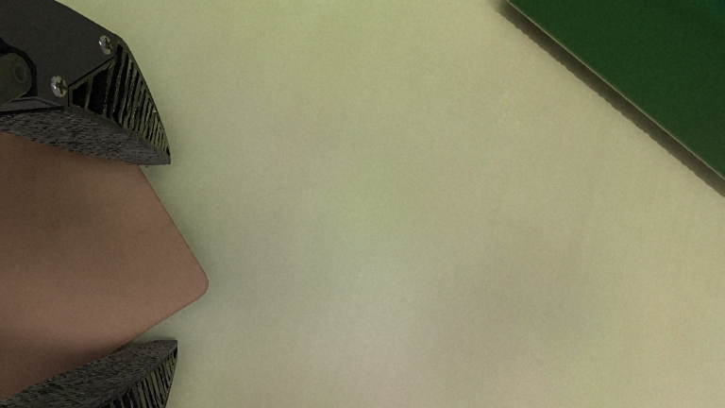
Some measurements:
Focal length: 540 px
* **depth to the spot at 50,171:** 180 millimeters.
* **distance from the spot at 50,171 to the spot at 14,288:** 39 millimeters.
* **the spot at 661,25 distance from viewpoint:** 199 millimeters.
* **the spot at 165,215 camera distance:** 190 millimeters.
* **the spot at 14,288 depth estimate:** 174 millimeters.
